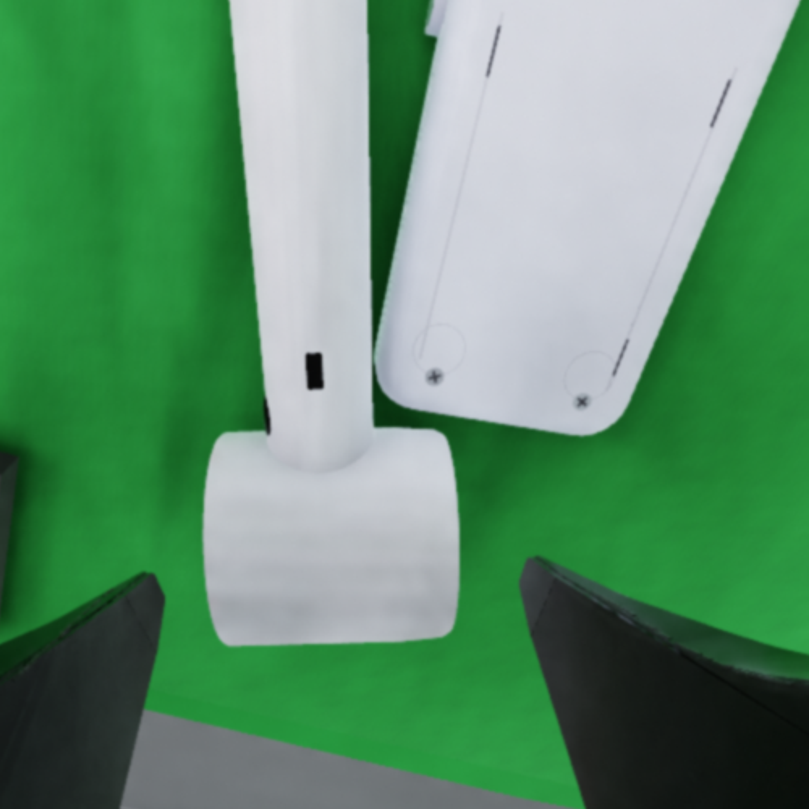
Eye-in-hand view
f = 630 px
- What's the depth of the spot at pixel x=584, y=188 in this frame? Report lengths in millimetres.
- 129 mm
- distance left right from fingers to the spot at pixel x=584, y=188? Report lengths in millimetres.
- 52 mm to the right
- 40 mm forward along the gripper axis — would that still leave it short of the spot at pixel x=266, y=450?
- no
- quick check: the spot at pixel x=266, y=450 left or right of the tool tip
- left
